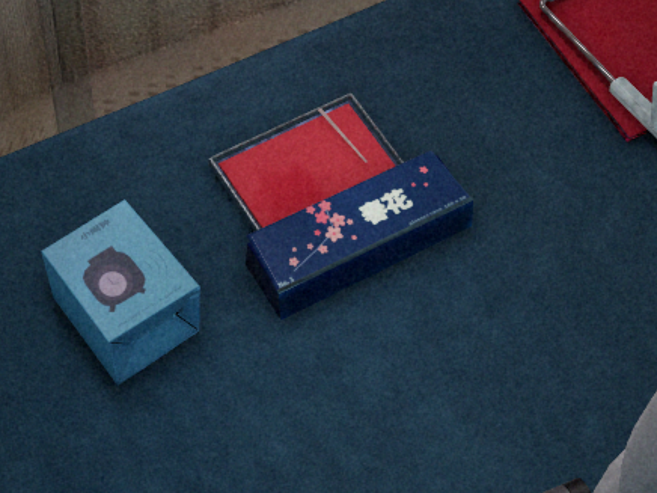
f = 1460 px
(1) Is point [385, 94] farther from the camera than point [262, 444], or is it the other way around?
Solution: point [385, 94]
(2) Is point [485, 12] farther from the camera than the dark blue box at [287, 273], or is it the other way around?
Solution: point [485, 12]
(3) Quick one: depth of the light blue box at [103, 264]? (Unit: cm)
Solution: around 98.1 centimetres
(4) If you measured from the camera, would point [488, 174] or point [216, 18] be closer?
Solution: point [488, 174]
(5) Estimate how far from the lens point [190, 204] is. (Unit: cm)
Solution: around 109.2 centimetres
(6) How far does point [161, 430] lie from the point of view of this shot? (Unit: cm)
Solution: around 100.0 centimetres
(7) Based on this photo, what's the distance between the light blue box at [103, 264] and point [262, 444]? (Unit: cm)
Solution: around 16.4 centimetres
(8) Compute the norm of the vector from the dark blue box at [287, 273] to point [216, 18]. (Unit: cm)
Solution: around 64.0 centimetres
